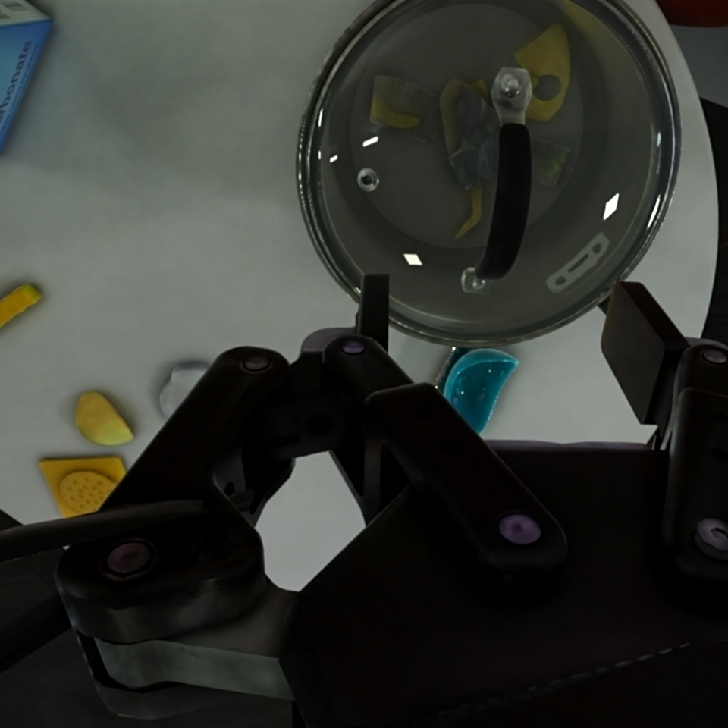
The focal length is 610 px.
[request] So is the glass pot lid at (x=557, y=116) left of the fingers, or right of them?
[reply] right
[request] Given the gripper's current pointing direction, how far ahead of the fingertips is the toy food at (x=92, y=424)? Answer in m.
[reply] ~0.214 meters
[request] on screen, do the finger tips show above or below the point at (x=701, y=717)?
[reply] above
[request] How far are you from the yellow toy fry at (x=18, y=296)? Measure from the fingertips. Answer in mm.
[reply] ~364 millimeters
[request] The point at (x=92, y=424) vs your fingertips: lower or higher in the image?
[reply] lower
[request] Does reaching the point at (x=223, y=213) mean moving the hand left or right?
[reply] left
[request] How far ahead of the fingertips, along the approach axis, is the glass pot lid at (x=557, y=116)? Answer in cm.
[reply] ~11.6 centimeters
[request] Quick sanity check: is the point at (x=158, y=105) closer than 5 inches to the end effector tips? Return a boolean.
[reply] false
